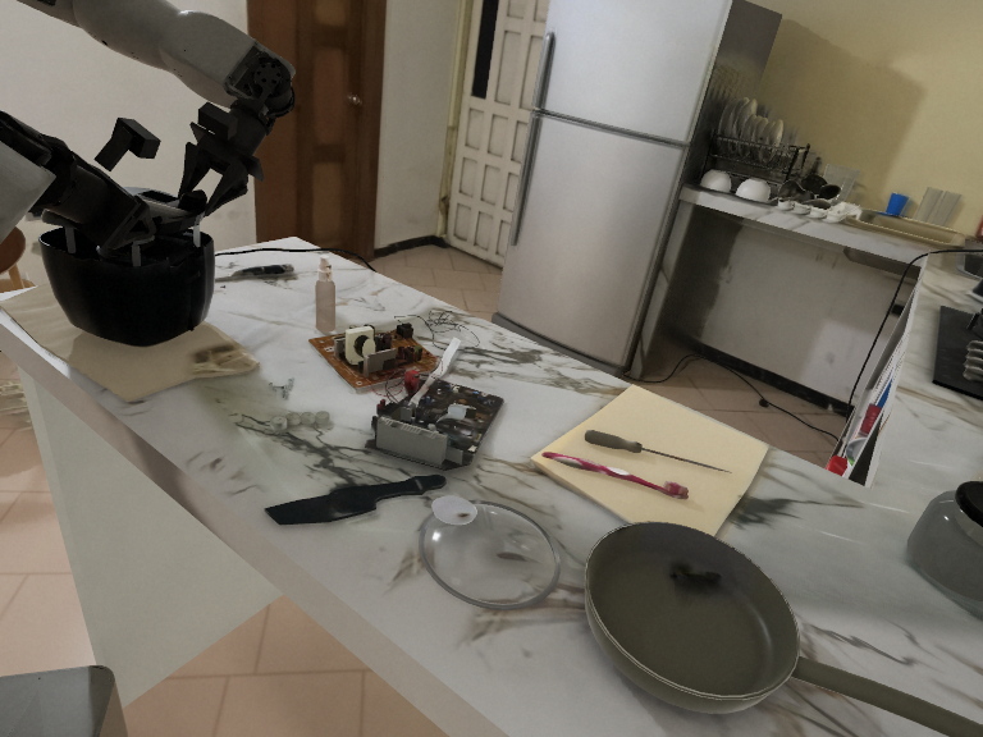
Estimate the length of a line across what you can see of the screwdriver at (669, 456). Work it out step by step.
True size ≈ 19.8 cm
Opposite edges: (585, 435), (729, 471)
Size in the image = √((729 − 585)² + (471 − 435)²) = 148 px
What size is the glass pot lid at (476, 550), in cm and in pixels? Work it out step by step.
True size ≈ 15.2 cm
Opposite edges: (420, 532), (559, 578)
Size in the image = √((559 − 420)² + (578 − 532)²) = 146 px
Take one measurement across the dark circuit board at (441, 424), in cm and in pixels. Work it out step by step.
True size ≈ 14.7 cm
Opposite edges: (376, 404), (483, 438)
Size in the image = √((483 − 376)² + (438 − 404)²) = 112 px
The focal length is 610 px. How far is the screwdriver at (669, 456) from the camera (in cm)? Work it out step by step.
Depth = focal length × true size ÷ size in the image = 610 × 19.8 ÷ 148 = 81.6 cm
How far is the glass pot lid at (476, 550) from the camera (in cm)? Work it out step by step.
Depth = focal length × true size ÷ size in the image = 610 × 15.2 ÷ 146 = 63.5 cm
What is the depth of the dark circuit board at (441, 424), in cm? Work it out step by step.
Depth = focal length × true size ÷ size in the image = 610 × 14.7 ÷ 112 = 80.1 cm
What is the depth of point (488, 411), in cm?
87.0
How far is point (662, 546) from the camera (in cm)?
66.7
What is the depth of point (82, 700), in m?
1.182
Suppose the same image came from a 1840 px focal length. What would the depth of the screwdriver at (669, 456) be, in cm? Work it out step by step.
Depth = focal length × true size ÷ size in the image = 1840 × 19.8 ÷ 148 = 246.2 cm
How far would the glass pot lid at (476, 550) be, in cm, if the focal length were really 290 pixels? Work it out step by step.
Depth = focal length × true size ÷ size in the image = 290 × 15.2 ÷ 146 = 30.2 cm
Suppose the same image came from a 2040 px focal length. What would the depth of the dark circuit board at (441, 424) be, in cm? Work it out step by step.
Depth = focal length × true size ÷ size in the image = 2040 × 14.7 ÷ 112 = 267.8 cm
